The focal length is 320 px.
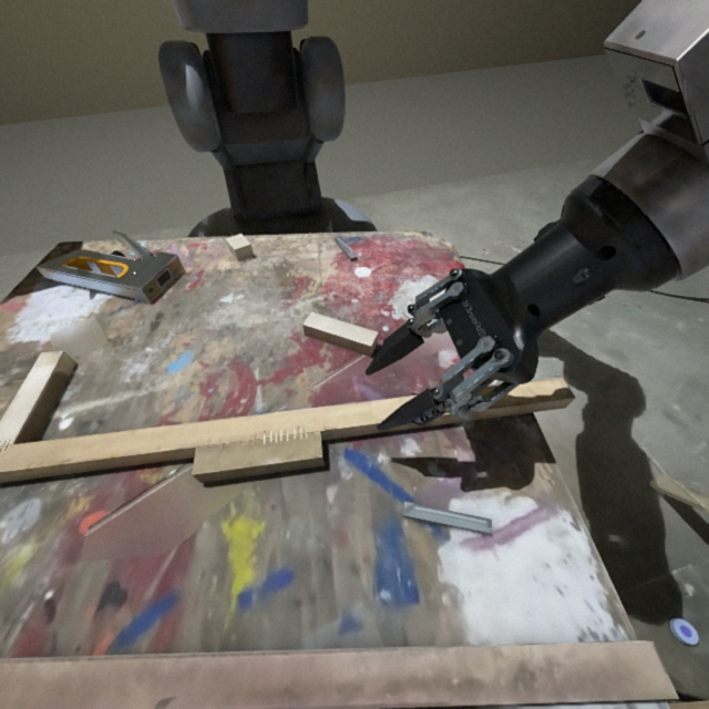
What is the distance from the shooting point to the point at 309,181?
75.0cm

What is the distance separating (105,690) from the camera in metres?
0.188

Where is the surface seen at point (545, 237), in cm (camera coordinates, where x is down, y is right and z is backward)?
(-6.7, 11.0, -18.6)

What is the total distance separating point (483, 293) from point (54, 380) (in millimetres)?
408

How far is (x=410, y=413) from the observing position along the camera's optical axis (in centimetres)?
22.9

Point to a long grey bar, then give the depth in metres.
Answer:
(461, 524), 0.251 metres

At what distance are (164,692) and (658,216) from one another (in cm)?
35.8

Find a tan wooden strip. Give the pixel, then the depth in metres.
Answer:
[239,437], 0.280 metres

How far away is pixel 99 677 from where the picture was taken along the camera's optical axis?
19.1 cm

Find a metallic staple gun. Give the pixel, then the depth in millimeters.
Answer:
(98,268), 445 millimeters

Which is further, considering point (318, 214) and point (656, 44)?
point (318, 214)

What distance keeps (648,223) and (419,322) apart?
0.460 ft

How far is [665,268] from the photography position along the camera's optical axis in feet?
0.507

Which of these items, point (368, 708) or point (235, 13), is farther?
point (235, 13)

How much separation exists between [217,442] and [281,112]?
57.3cm

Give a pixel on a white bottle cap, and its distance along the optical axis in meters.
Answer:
[690,634], 0.545 meters

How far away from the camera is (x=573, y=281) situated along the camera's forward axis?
173mm

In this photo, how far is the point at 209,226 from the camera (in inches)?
35.07

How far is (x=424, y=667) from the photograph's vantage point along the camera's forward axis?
0.195 meters

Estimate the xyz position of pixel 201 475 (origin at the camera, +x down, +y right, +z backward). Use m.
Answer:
(0.099, -0.125, -0.263)

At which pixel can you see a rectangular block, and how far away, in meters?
(351, 334), 0.359 meters

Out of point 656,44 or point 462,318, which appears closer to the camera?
point 656,44
